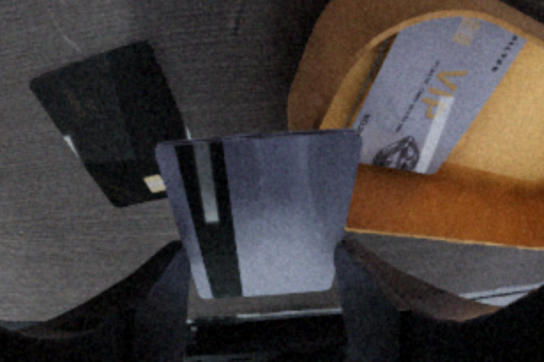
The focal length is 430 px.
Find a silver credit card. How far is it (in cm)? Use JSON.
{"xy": [258, 193], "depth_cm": 12.4}
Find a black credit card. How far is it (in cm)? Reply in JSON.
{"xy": [117, 83], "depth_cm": 15.6}
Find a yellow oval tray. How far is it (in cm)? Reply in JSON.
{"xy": [518, 152], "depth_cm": 19.7}
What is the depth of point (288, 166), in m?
0.116
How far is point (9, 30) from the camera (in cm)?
13.1
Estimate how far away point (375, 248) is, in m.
0.269
